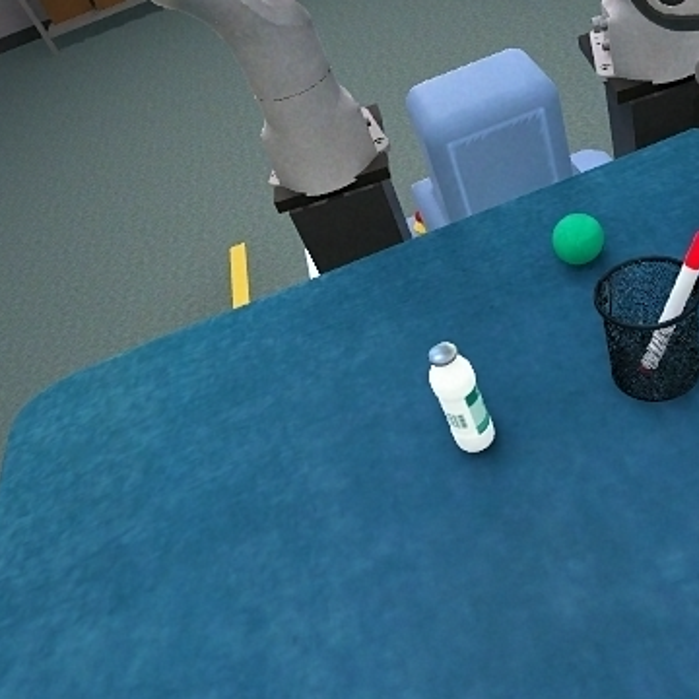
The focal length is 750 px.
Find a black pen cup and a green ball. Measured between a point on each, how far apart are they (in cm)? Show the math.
Black pen cup: pixel (672, 383), depth ≈ 65.6 cm
Green ball: pixel (581, 239), depth ≈ 79.0 cm
Gap across the image ≈ 15.5 cm
Depth gap = 79.0 - 65.6 = 13.4 cm
Straight-line distance = √(gap across the image² + depth gap²) = √(15.5² + 13.4²) = 20.5 cm
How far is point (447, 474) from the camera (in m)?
0.680
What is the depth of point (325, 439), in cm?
75.1
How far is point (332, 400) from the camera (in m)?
0.786
